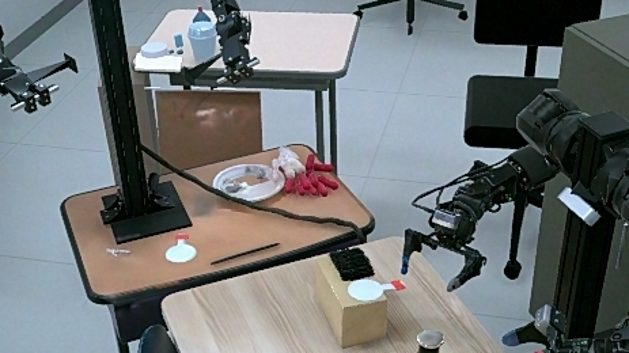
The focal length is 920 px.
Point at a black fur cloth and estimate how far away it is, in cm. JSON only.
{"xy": [349, 268], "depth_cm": 191.5}
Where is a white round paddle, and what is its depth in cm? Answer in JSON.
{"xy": [366, 287], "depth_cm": 186.8}
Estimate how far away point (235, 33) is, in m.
2.053
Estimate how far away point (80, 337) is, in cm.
303.6
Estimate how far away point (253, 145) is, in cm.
293.0
